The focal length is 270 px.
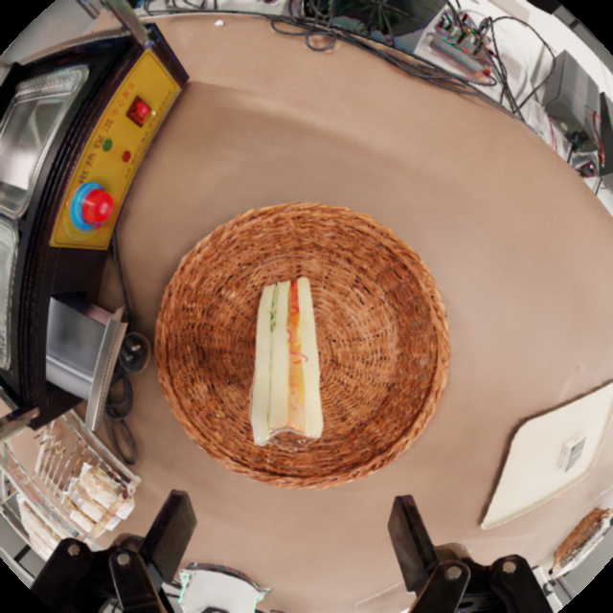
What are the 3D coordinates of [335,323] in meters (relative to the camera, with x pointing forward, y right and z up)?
(0.269, 0.029, -0.017)

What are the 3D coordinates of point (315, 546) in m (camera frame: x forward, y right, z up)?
(0.339, 0.016, -0.409)

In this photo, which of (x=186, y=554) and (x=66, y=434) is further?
(x=186, y=554)

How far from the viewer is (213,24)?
0.806 ft

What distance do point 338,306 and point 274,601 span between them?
0.725 m

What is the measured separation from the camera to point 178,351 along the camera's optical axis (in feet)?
0.873

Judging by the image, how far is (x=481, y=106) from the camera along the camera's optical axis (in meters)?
0.259

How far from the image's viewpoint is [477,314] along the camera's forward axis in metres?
0.292

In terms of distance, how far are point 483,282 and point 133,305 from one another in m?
0.437

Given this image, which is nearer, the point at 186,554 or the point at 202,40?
the point at 202,40

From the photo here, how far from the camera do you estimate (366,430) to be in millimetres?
281

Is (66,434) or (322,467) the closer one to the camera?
(322,467)

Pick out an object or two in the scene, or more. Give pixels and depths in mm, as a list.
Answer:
- white tray (540, 471): 320 mm
- black food machine (76, 202): 188 mm
- brown basket (315, 215): 225 mm
- wire rack (107, 517): 224 mm
- sandwich (285, 370): 203 mm

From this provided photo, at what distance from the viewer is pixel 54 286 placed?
0.650ft

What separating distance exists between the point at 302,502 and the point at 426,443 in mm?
196

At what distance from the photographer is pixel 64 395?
0.245m

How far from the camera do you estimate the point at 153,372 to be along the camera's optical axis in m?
0.305

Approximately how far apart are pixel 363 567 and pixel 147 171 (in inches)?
29.54
